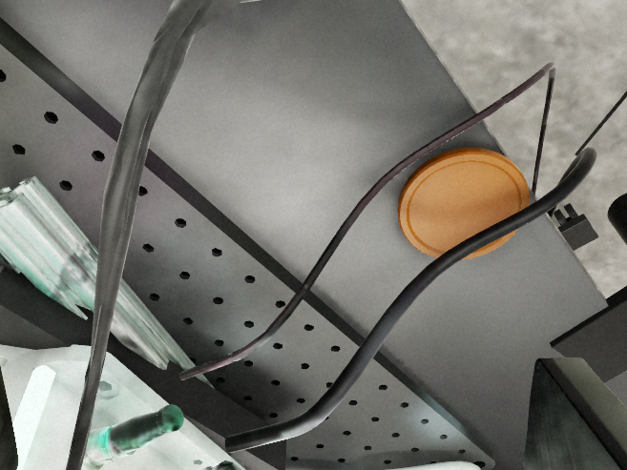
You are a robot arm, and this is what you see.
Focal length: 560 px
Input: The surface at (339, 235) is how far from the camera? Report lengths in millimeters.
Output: 241 millimetres
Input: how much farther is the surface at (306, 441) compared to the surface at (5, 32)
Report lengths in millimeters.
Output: 167 millimetres
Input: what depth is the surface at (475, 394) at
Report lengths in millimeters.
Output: 392 millimetres
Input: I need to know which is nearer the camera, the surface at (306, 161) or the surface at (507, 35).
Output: the surface at (306, 161)
